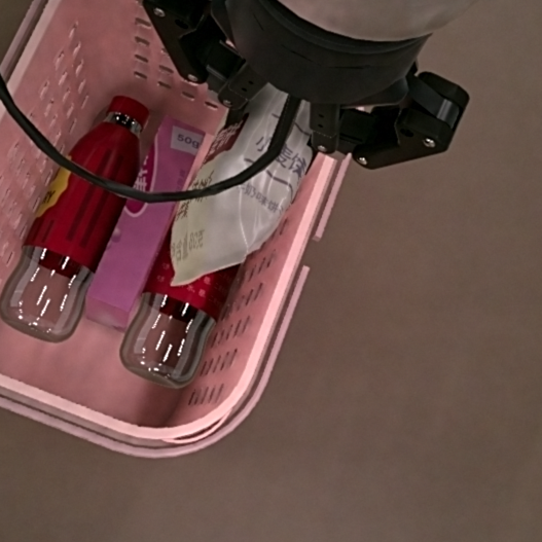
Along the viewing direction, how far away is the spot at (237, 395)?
55.1 cm

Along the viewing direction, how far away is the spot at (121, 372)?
71.4 cm

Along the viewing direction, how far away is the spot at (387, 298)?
76.8 cm

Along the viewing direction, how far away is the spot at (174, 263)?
50.2 cm

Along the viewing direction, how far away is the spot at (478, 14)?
84.8 cm

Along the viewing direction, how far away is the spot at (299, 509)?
71.5 cm

